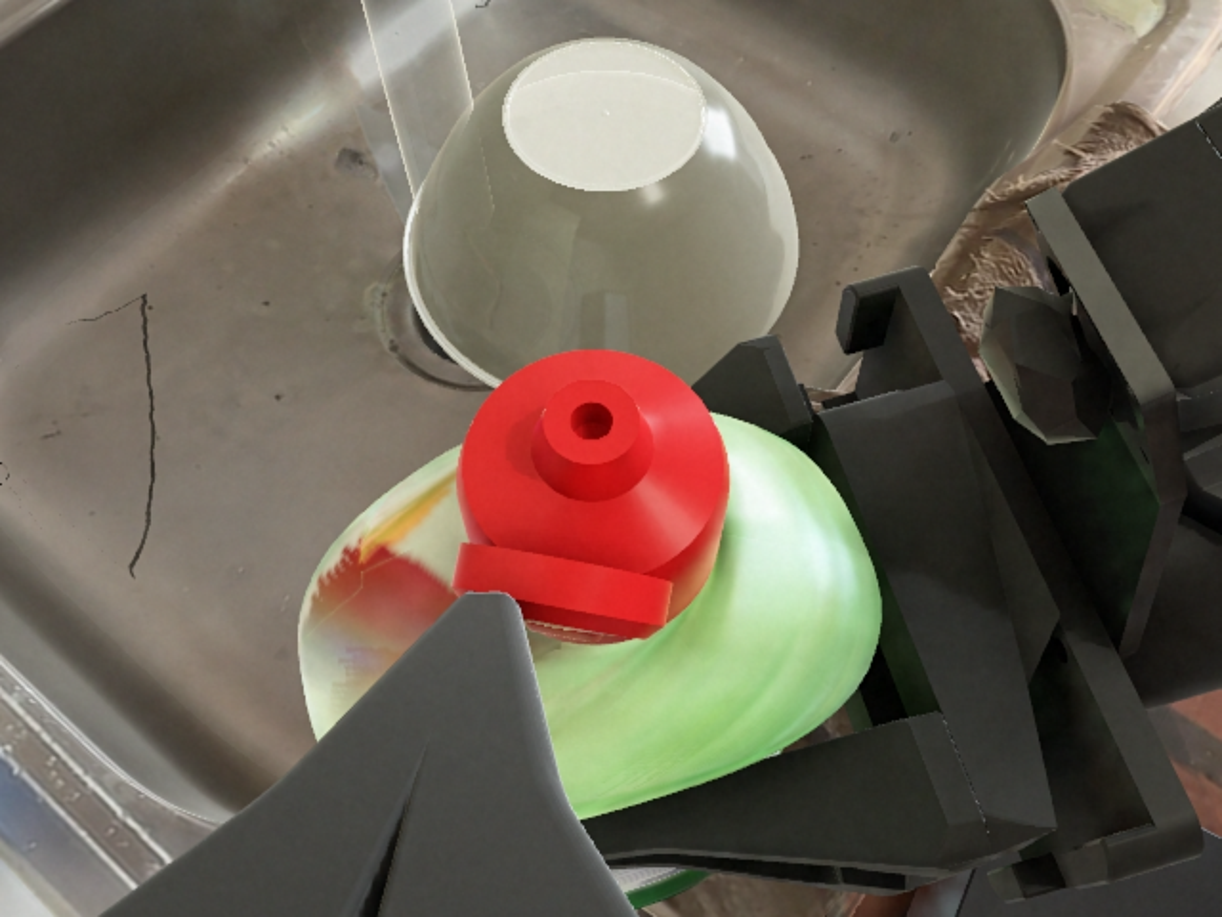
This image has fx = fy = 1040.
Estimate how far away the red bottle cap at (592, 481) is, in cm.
10.6
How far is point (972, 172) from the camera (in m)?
0.595
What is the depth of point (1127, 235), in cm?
10.1
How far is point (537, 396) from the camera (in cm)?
10.5
